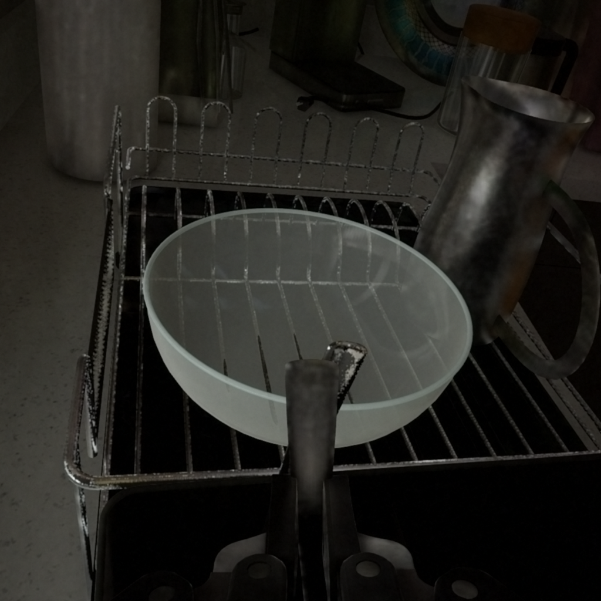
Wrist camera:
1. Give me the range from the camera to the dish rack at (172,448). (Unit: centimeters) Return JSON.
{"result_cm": 35.1}
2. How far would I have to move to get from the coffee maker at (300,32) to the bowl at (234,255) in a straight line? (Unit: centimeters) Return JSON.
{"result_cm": 84.1}
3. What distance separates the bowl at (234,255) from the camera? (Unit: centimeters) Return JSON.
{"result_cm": 40.3}
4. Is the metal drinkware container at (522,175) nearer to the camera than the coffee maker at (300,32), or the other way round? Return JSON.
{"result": "metal drinkware container"}
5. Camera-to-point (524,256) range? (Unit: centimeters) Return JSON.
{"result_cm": 38.0}
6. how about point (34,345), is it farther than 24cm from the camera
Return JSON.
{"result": true}
